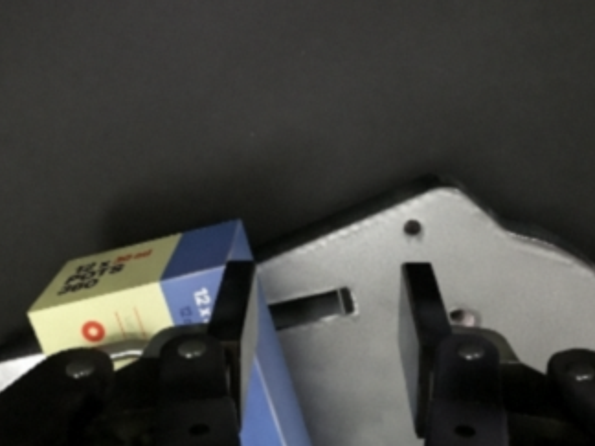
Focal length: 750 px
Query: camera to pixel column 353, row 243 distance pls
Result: ~0.296 m
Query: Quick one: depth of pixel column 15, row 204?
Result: ~0.317 m
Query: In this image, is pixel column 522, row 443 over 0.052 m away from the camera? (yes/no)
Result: Yes
